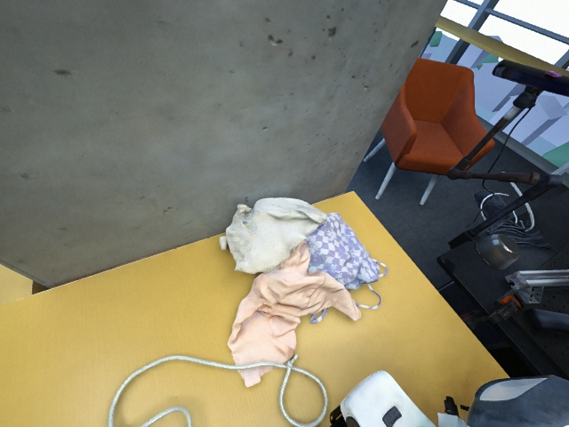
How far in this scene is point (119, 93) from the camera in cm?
25.3

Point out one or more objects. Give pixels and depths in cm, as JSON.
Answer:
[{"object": "white rope", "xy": [171, 358], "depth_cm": 39.2}, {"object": "cream cloth", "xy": [281, 217], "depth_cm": 47.6}, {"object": "peach cloth", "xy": [290, 280], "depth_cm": 41.1}]

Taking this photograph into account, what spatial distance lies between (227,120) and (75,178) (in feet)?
0.71

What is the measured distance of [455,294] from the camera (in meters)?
1.23

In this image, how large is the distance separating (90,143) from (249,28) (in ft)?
0.77

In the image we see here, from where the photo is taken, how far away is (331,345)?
447 millimetres

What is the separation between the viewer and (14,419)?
32.9cm

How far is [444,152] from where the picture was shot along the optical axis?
57.94 inches

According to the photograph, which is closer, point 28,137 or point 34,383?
point 28,137

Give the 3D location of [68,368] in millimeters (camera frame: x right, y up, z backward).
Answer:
(-351, -252, -370)

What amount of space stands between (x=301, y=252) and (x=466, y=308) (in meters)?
1.24

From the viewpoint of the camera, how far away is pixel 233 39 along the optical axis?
0.26 metres

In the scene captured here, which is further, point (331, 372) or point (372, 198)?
point (372, 198)

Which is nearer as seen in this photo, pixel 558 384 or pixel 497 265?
pixel 558 384

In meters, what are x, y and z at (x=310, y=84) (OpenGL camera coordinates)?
(0.041, 0.202, -0.355)

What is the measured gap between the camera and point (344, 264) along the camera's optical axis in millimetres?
466

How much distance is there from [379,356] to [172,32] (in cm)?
59.6

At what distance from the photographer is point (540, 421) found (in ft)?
0.52
